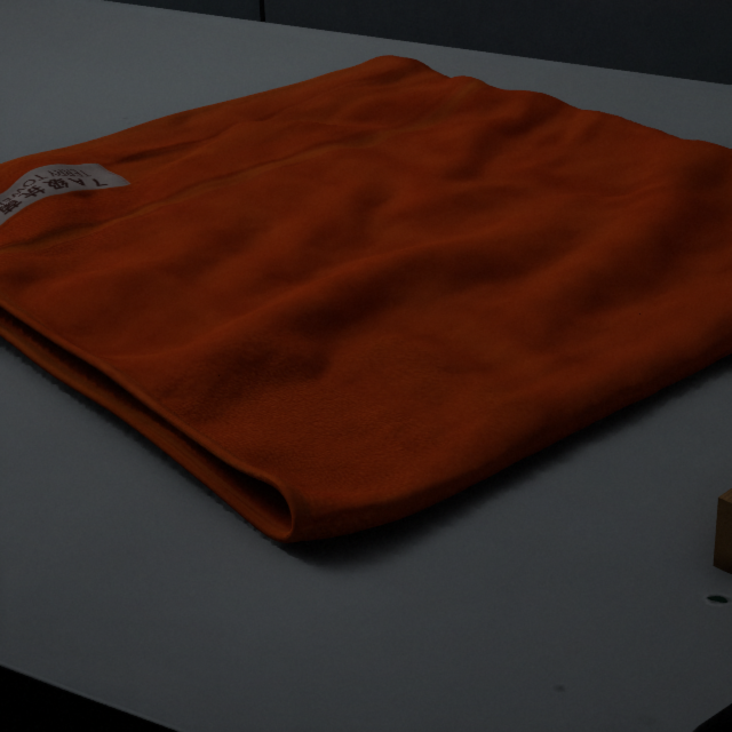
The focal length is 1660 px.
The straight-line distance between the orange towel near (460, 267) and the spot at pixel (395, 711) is 259 mm.
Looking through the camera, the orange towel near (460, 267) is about 674 mm away.
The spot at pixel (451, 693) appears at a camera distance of 461 mm.
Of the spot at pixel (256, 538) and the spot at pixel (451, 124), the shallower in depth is the spot at pixel (256, 538).
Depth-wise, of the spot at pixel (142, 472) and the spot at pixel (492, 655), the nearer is the spot at pixel (492, 655).
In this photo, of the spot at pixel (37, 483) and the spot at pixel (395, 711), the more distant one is the spot at pixel (37, 483).
